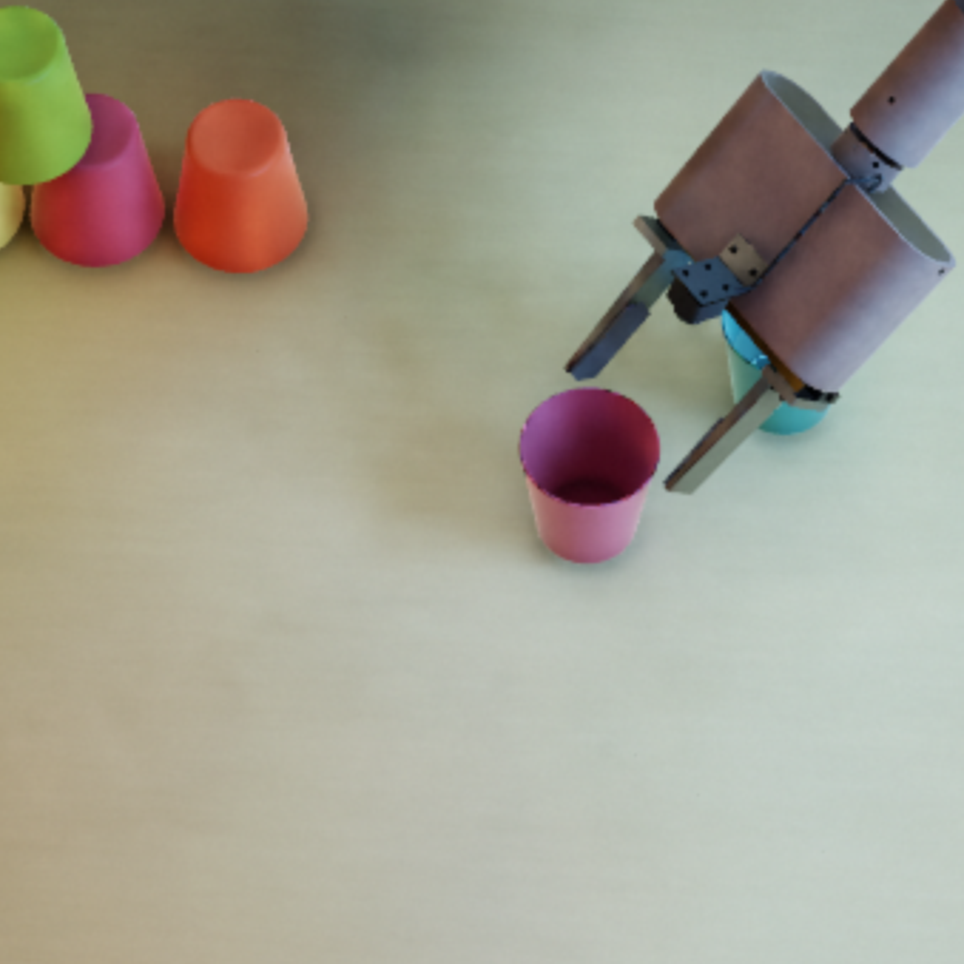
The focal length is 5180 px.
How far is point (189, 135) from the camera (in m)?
2.877
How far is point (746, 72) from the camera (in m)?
3.006
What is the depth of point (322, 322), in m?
2.911
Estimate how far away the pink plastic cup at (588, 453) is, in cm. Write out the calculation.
Real size ≈ 9.7 cm
Opposite edges: (588, 386), (588, 562)
Size in the image = 562 - 386 = 176 px
Distance = focal length * real size / size in the image = 5180 * 9.7 / 176 = 285.5 cm
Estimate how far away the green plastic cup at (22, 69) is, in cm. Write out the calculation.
Real size ≈ 10.1 cm
Opposite edges: (22, 5), (22, 184)
Size in the image = 184 - 5 = 179 px
Distance = focal length * real size / size in the image = 5180 * 10.1 / 179 = 292.3 cm
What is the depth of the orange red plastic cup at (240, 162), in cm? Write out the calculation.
Real size ≈ 10.0 cm
Opposite edges: (240, 100), (240, 272)
Size in the image = 272 - 100 = 172 px
Distance = focal length * real size / size in the image = 5180 * 10.0 / 172 = 301.2 cm
